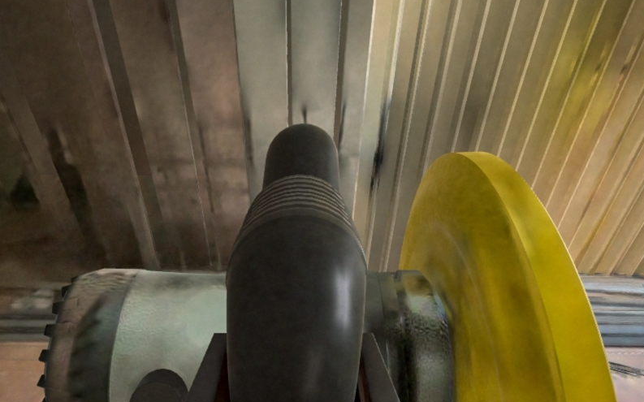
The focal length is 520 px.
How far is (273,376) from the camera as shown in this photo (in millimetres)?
105

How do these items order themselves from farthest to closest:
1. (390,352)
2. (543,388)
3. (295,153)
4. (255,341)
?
(390,352) > (295,153) > (543,388) > (255,341)

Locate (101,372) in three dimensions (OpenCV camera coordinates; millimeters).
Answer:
(-122, 95, 284)

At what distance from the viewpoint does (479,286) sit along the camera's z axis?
0.247m

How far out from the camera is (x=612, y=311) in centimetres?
173.4

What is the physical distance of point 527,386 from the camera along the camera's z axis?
0.203 meters

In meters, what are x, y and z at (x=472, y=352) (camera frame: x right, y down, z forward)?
(0.073, 0.074, 0.258)

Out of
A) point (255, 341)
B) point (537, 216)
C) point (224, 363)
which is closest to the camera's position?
point (255, 341)

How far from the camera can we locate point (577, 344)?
0.194 meters

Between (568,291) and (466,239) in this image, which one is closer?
(568,291)

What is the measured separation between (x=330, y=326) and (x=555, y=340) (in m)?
0.122

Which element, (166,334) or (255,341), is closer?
(255,341)

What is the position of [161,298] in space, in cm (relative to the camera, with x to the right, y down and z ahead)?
(-9.6, 5.8, 30.6)

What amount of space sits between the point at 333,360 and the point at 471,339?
173mm

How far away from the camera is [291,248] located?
0.119 meters

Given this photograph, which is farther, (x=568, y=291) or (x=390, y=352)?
(x=390, y=352)

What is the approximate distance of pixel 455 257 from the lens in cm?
29.1

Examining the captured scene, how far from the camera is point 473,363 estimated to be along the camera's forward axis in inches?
10.05

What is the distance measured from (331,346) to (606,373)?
0.430 feet

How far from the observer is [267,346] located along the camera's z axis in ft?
0.351

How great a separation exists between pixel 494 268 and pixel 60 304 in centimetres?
24.1

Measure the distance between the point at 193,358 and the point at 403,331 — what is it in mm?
118
